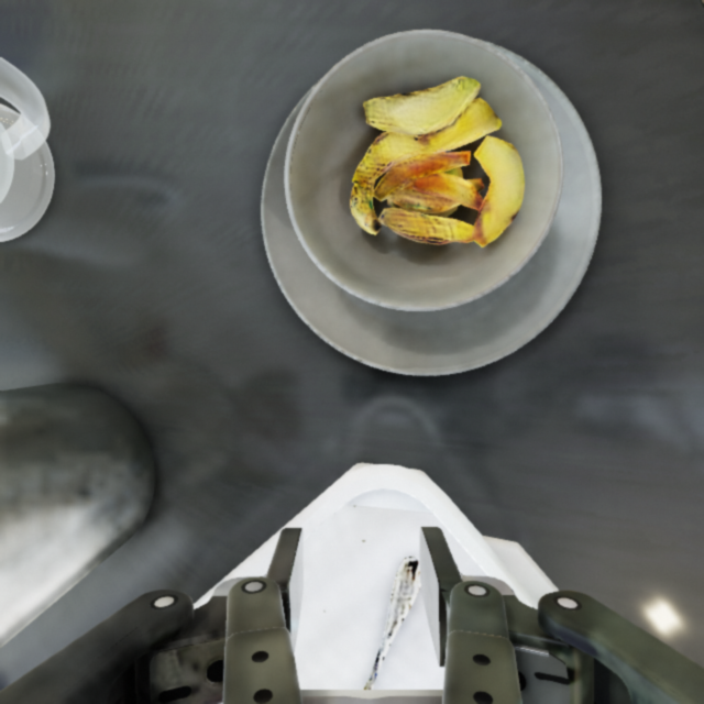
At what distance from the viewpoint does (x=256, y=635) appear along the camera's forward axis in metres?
0.088

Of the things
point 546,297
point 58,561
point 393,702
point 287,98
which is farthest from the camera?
point 287,98

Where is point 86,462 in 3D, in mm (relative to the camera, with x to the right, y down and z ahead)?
(-149, 62, 271)

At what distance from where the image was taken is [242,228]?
1.067 ft

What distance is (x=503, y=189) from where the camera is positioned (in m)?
0.265

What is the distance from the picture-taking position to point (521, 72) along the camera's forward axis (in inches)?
9.14

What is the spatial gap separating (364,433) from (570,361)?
141mm

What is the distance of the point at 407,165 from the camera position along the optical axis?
28.0 cm

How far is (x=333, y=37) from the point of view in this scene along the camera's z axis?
31.3 cm

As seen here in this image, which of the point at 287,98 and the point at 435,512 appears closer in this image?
the point at 435,512

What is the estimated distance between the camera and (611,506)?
1.027ft

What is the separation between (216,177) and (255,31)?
0.098 m

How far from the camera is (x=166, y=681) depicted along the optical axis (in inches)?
3.95

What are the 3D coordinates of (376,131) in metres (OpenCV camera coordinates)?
(0.015, -0.134, 0.293)

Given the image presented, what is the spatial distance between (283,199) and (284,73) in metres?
0.088

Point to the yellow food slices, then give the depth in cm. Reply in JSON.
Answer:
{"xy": [446, 120], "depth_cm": 26.5}

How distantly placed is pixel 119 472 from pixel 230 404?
0.079 m

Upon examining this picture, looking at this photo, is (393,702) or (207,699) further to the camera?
(207,699)

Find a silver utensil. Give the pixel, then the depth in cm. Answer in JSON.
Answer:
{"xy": [405, 586], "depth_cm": 32.1}
